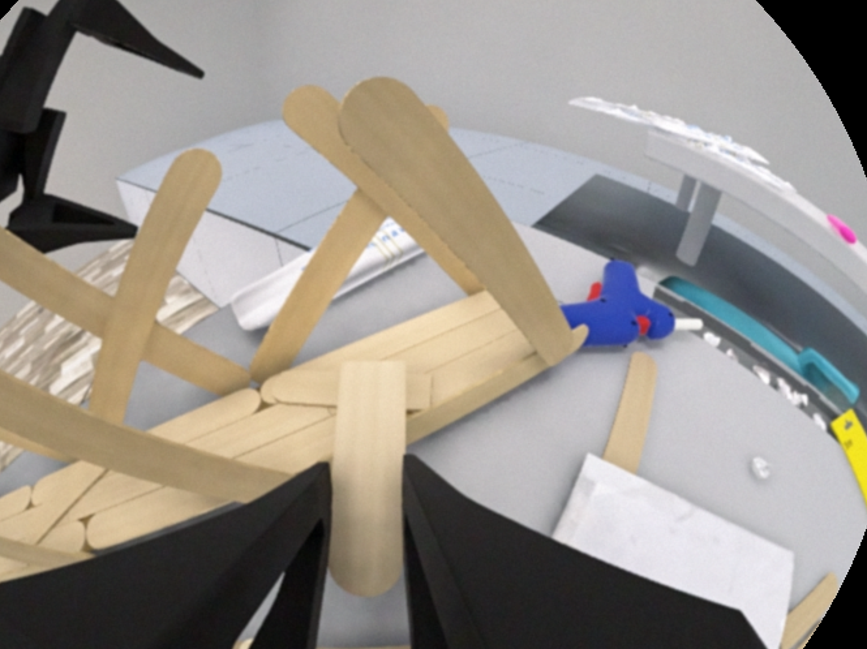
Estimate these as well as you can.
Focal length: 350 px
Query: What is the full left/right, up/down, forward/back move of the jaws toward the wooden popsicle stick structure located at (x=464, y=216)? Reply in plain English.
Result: Shift 0.025 meters to the right, 0.064 meters up and 0.020 meters forward.
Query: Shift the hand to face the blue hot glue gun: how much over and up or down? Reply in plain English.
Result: It needs 0.143 meters to the right and 0.026 meters up.
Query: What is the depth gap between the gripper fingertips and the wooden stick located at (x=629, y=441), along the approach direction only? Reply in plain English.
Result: The wooden stick located at (x=629, y=441): 0.047 meters.
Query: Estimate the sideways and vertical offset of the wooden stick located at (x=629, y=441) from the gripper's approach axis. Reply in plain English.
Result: To line the gripper up with the wooden stick located at (x=629, y=441) in its own frame, it should move 0.120 meters to the right and 0.024 meters down.
